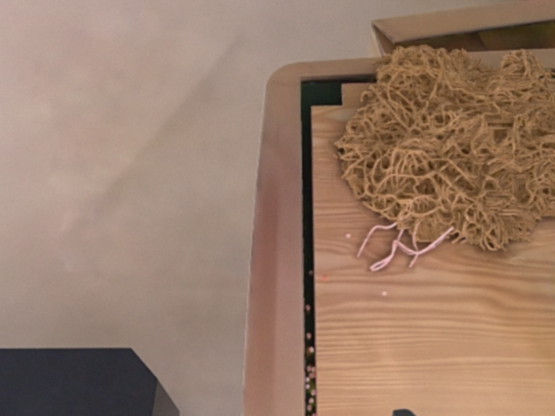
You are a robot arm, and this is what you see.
<question>I'd like the distance from the camera to the spot at x=315, y=370. Answer in cm. Number only.</question>
<answer>55.8</answer>
<question>Which is closer: the spot at x=38, y=388, the spot at x=507, y=88?</question>
<answer>spot at x=507, y=88</answer>
<question>Estimate how far from the lens the spot at x=398, y=291 is. Answer in cm. Number only.</question>
<answer>59.4</answer>
<question>which of the spot at x=520, y=274 and the spot at x=417, y=21 does the camera see from farther away</question>
<answer>spot at x=417, y=21</answer>
<question>does the spot at x=345, y=325 sit further than 100 cm away from the lens
Answer yes or no.</question>
<answer>No</answer>
